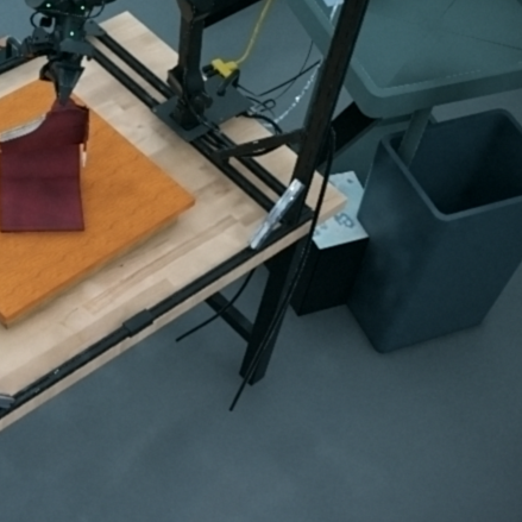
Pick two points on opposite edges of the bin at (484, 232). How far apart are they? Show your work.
True size: about 70.8 cm
Opposite edges: (364, 332), (508, 111)
Apparent size = sqrt((508 - 364)^2 + (332 - 111)^2) = 264 px
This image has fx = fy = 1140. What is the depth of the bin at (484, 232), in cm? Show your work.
Distance = focal length * true size / apparent size = 1140 * 70.8 / 264 = 305.7 cm
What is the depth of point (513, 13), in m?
2.945
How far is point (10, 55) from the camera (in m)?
2.720
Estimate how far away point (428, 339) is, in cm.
321.6
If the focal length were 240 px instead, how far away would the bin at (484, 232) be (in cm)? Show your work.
Distance = focal length * true size / apparent size = 240 * 70.8 / 264 = 64.4 cm
